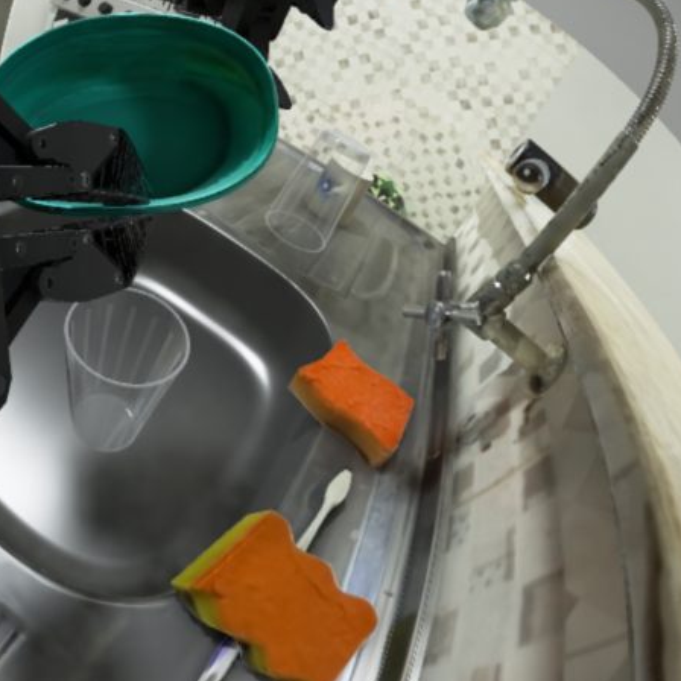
closer: the orange sponge near (289, 602) or the ribbed glass near (107, 342) = the orange sponge
distance camera to the tap handle near (443, 309) = 23.7cm
the white toothbrush near (222, 655) depth value = 16.9cm
range to pixel (14, 126) = 7.4cm
